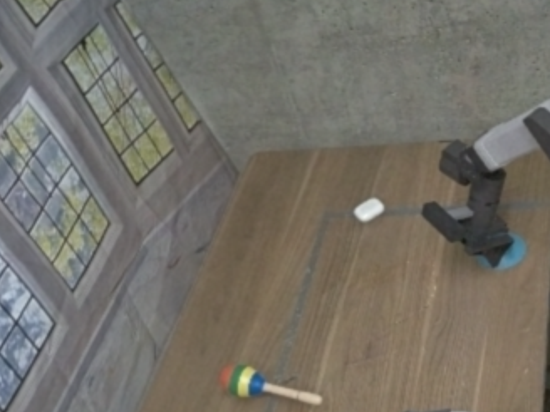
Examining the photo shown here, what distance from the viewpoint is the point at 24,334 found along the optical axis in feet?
4.340

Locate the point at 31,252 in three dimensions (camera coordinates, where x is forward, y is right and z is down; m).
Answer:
(1.353, -0.369, 0.071)

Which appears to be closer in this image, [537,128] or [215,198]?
[537,128]

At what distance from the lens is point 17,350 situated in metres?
1.306

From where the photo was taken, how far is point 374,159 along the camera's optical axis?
75.26 inches

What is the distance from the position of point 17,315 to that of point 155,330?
40.7cm

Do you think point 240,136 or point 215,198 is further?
point 240,136

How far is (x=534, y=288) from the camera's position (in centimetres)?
150.2

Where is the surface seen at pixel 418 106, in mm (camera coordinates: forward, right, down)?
(1840, 311, -217)

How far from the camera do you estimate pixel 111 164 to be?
1.573 m

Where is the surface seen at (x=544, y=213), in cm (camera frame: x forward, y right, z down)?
(162.8, 52.6, 1.4)

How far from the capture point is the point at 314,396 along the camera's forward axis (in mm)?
1466

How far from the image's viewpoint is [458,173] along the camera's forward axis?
4.826 ft

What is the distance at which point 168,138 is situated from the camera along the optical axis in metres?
1.760

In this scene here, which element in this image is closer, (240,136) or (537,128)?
(537,128)

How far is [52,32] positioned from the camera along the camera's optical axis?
147.0 centimetres

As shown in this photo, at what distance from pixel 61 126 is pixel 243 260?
0.513 metres

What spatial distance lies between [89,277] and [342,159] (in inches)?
27.43

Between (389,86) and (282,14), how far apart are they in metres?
0.270

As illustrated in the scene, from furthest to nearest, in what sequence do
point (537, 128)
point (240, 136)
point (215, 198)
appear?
point (240, 136) > point (215, 198) > point (537, 128)

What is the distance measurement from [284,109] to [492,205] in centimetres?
64.9

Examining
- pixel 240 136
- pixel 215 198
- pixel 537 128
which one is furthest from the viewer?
pixel 240 136

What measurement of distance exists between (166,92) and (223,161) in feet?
0.827
